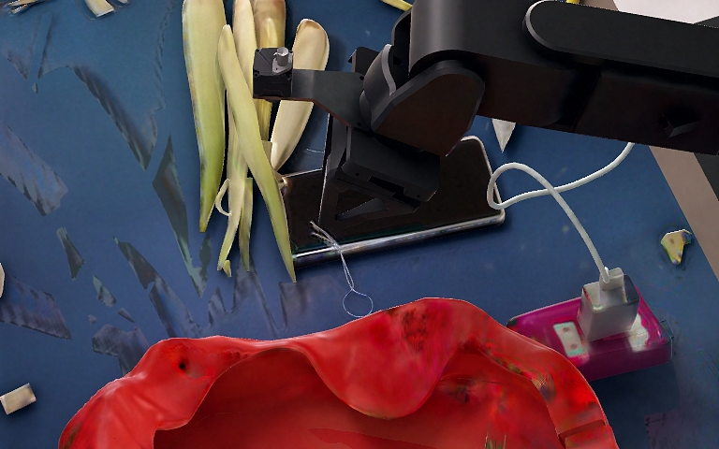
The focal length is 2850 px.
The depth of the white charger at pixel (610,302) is 1.97 metres.
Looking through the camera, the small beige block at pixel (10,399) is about 2.03 metres away.
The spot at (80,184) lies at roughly 2.14 metres from the camera.
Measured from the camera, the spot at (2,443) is 2.02 metres away.
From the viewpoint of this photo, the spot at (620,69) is 1.80 metres away.
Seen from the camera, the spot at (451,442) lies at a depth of 2.00 metres.
